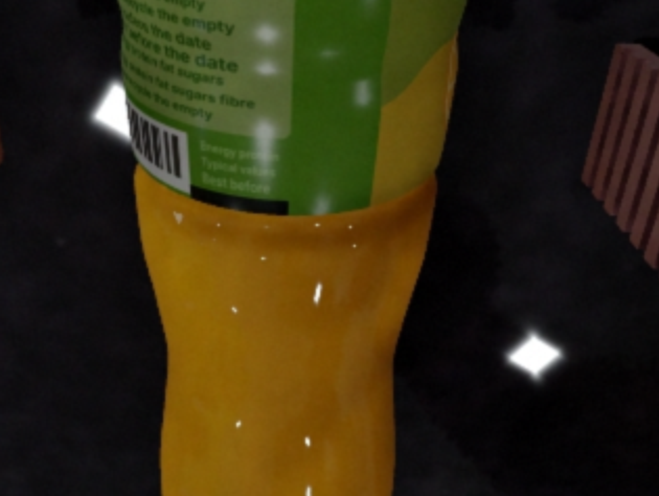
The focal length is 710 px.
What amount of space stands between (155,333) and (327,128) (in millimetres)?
93

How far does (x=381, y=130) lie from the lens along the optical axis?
0.283 feet

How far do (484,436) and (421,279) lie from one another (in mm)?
53

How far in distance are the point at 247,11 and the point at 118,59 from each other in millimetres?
57

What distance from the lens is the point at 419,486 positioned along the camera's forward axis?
0.637 feet

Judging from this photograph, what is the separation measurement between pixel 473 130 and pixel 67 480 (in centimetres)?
13.8

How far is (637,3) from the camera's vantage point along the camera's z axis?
12.2cm

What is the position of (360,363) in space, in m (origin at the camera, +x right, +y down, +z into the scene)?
(0.005, 0.018, 0.112)

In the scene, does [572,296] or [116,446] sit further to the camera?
[116,446]

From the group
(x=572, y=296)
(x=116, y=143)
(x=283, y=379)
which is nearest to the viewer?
(x=283, y=379)

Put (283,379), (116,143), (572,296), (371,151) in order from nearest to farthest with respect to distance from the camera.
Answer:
(371,151) < (283,379) < (116,143) < (572,296)

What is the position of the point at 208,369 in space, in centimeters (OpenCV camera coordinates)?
(-1.9, 1.9, 11.1)

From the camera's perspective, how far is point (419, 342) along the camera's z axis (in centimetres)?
16.5

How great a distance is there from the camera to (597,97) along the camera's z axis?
0.132 meters

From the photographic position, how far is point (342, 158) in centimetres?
8.6

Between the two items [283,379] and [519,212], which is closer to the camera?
[283,379]

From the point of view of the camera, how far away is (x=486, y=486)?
7.68 inches

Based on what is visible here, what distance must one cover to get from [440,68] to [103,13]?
0.063m

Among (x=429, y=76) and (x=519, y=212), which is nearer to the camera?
(x=429, y=76)

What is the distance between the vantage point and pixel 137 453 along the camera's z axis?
7.22 inches

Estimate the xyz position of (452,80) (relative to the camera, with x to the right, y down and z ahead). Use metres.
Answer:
(0.017, -0.022, 0.095)

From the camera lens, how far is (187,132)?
0.086 meters

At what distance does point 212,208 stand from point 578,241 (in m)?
0.089
